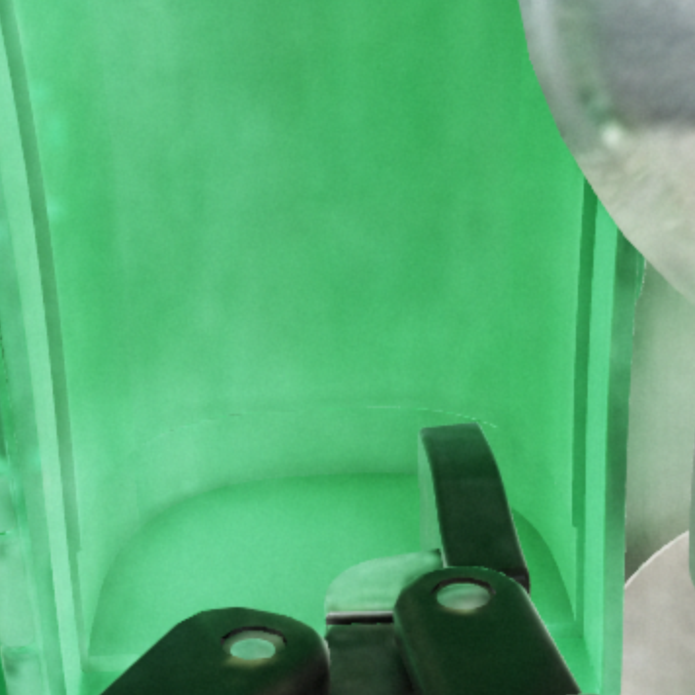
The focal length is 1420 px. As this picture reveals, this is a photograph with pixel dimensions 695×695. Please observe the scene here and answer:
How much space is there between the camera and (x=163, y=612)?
0.200 m

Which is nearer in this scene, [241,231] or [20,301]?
[20,301]

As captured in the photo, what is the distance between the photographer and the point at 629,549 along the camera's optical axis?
21.2 cm

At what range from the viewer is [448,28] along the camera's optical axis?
183 millimetres

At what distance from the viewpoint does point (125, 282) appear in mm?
192

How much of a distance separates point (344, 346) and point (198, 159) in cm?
3.5

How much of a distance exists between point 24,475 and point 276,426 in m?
0.050

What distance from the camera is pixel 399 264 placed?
0.199 metres

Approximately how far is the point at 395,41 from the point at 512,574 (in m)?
0.081

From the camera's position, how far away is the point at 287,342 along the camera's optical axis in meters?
0.203

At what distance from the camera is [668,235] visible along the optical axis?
0.139m

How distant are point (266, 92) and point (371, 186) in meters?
0.019

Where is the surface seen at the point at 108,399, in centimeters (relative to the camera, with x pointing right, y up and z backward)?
(-3.3, -0.7, -19.5)

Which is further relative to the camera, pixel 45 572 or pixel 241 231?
pixel 241 231

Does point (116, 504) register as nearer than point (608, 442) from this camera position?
No

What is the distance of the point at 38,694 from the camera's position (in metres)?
0.182

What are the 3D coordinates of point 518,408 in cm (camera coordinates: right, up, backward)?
(2.4, -0.9, -20.2)

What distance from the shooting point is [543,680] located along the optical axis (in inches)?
4.22

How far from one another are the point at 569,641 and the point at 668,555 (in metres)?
0.019

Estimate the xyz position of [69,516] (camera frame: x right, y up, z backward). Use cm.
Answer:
(-3.6, -2.2, -18.6)

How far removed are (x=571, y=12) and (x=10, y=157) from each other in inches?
2.53
